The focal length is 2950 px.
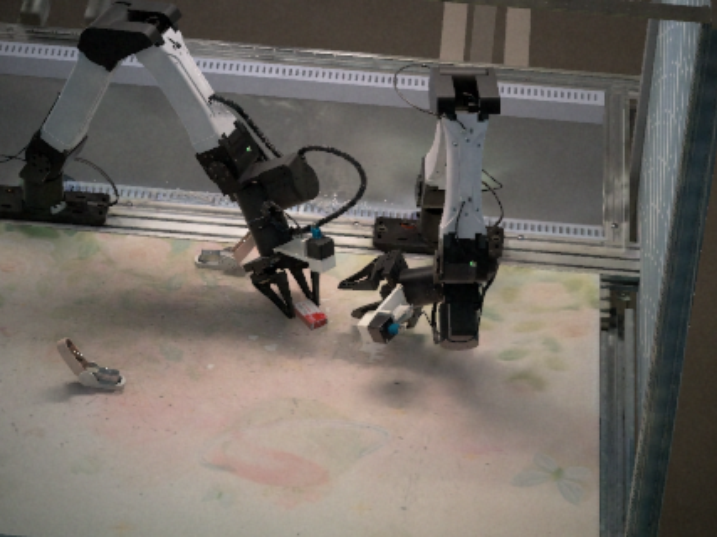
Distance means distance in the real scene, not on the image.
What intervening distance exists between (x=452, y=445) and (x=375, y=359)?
21.5 cm

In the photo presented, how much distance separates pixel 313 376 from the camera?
4256mm

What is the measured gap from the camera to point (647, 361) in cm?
415.7

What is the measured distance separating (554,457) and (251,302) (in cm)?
54.5

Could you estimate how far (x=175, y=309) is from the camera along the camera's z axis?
4.37 metres

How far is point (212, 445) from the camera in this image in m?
4.12

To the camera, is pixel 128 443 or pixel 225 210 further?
pixel 225 210

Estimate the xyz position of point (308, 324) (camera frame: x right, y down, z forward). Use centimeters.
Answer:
(-7.4, 8.3, 434.3)

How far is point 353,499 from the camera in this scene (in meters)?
4.05

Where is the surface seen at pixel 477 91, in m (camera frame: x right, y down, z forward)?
(0.170, -0.252, 4.194)

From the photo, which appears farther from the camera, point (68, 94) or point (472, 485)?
point (68, 94)

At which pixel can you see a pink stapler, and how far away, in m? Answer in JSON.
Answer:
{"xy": [89, 371], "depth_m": 4.201}

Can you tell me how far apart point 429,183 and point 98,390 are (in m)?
0.59

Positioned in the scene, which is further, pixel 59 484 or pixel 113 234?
pixel 113 234

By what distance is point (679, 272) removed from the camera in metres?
3.56

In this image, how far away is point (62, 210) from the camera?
4.52m

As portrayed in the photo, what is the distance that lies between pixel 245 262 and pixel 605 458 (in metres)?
0.66

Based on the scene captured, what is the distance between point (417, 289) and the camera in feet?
13.97
